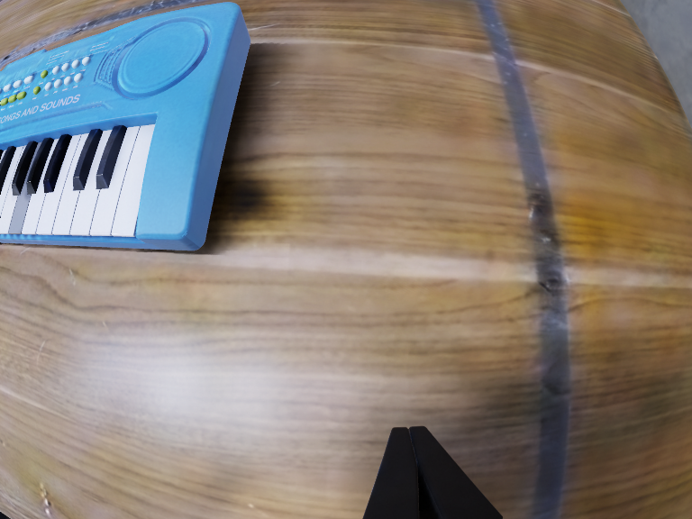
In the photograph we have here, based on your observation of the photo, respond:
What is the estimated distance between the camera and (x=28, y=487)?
5.66 inches

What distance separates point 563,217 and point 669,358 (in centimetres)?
13.0

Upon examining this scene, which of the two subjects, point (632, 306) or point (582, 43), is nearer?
point (632, 306)

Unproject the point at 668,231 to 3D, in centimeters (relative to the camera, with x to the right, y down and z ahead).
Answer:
(24.4, -2.2, 19.4)

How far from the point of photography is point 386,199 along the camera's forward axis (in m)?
0.20

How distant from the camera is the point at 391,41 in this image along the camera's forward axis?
0.24 meters

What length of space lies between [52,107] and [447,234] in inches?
10.62

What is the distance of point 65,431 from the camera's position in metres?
0.16

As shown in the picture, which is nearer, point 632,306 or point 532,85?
point 632,306

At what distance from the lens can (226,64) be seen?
0.17 metres

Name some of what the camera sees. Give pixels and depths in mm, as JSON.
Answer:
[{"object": "blue keyboard", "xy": [132, 94], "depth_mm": 169}]

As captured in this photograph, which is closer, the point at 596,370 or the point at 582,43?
the point at 596,370

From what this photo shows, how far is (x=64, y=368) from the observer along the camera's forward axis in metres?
0.17

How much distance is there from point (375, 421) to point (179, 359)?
10.8cm

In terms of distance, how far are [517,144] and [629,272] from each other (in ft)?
0.38

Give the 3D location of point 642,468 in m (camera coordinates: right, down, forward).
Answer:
(0.195, 0.137, 0.149)

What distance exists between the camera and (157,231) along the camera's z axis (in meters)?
0.16

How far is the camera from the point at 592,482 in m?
0.15
